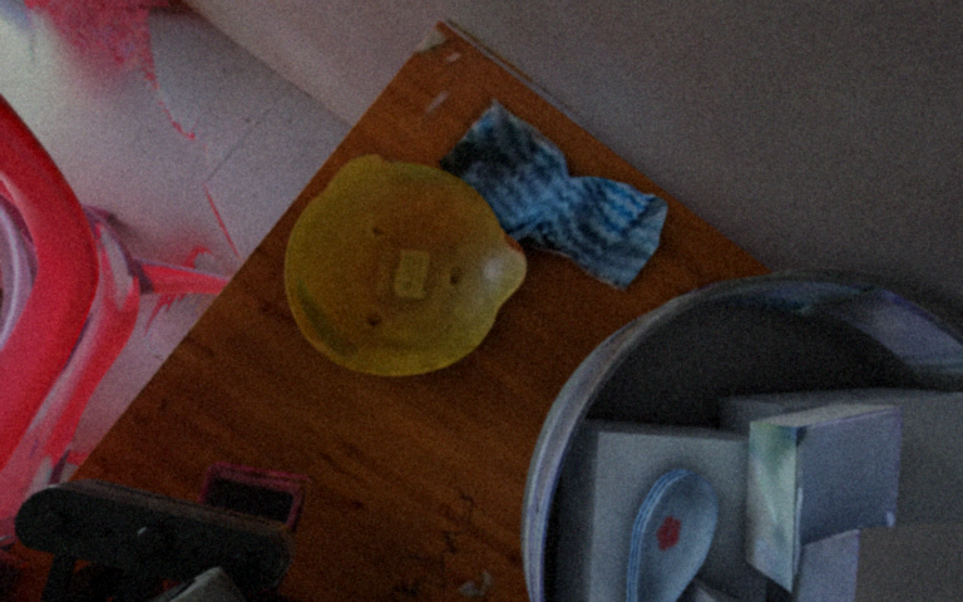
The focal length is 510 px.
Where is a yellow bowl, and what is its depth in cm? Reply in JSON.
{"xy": [438, 246], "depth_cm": 48.9}
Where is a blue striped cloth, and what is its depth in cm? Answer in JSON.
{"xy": [538, 179], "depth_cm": 50.2}
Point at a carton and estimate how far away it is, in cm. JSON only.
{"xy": [840, 487], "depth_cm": 25.9}
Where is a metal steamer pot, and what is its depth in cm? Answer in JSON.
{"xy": [788, 344], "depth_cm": 40.1}
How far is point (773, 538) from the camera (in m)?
0.274
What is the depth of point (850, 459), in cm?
26.2
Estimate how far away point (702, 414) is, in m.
0.386
